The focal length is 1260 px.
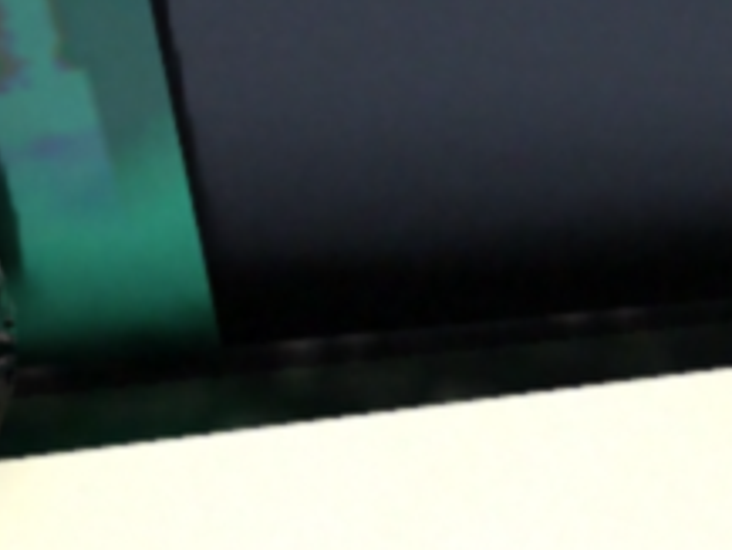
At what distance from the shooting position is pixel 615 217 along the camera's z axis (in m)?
0.286

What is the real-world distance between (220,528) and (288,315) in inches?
2.39

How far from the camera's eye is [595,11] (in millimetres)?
243

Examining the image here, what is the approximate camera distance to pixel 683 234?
29.9 centimetres

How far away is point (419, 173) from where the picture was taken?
10.10 inches

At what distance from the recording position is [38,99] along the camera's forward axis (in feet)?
0.634

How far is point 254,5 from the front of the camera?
21.8 cm

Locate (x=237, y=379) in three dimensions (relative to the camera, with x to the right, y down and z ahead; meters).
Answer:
(-0.024, 0.020, 0.238)

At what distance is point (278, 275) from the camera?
262mm

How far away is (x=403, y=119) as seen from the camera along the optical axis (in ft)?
0.806

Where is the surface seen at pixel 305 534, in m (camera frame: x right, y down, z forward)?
(-0.011, 0.049, 0.234)

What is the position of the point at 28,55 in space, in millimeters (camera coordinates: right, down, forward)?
(-48, -31, 188)

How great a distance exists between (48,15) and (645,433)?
140 millimetres

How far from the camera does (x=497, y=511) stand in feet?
0.825
